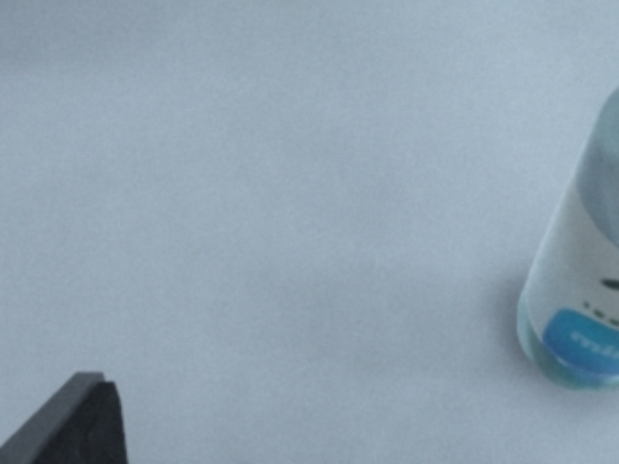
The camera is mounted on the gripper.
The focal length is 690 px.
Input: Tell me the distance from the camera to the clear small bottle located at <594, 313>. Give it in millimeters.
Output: 147 millimetres
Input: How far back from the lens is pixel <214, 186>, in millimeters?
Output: 228 millimetres
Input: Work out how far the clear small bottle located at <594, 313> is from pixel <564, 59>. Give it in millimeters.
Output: 133 millimetres
